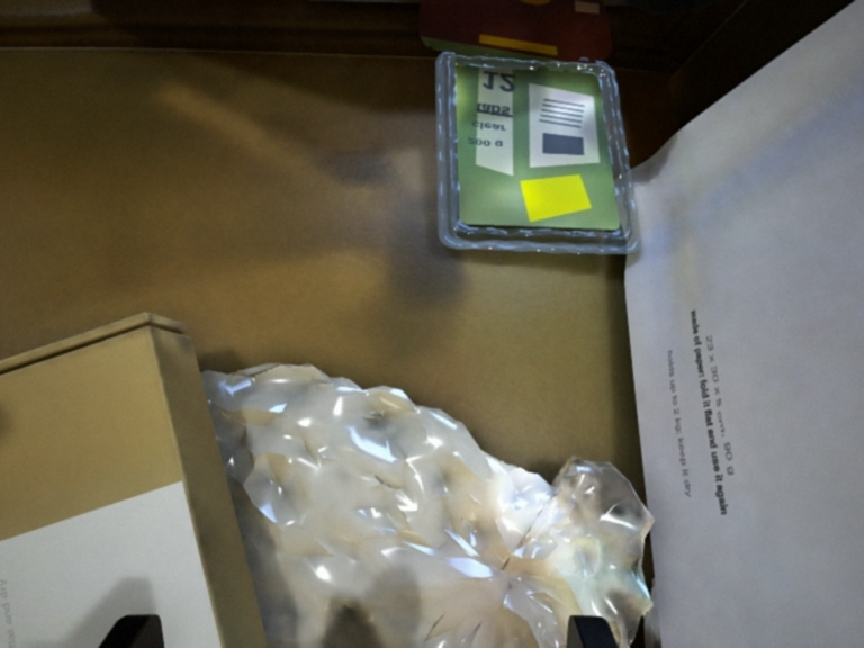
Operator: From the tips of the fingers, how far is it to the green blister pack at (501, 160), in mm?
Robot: 185 millimetres
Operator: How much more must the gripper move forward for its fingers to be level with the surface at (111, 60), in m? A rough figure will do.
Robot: 0.19 metres
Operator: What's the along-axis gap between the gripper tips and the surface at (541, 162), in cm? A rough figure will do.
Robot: 15 centimetres
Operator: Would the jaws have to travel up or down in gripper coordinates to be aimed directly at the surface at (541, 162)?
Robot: Up
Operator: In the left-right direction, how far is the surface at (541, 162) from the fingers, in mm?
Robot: Right: 65 millimetres
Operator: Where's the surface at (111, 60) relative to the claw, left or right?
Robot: Left
